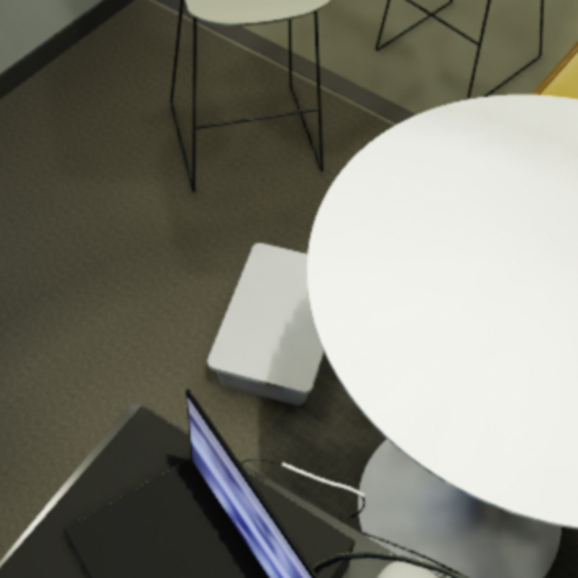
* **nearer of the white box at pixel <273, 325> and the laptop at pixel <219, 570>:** The laptop
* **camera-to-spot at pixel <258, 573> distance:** 5 feet
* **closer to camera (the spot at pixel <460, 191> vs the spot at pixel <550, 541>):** The spot at pixel <460, 191>
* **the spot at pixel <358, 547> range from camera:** 5 feet
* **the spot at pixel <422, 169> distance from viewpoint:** 6 feet
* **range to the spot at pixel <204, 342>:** 9 feet
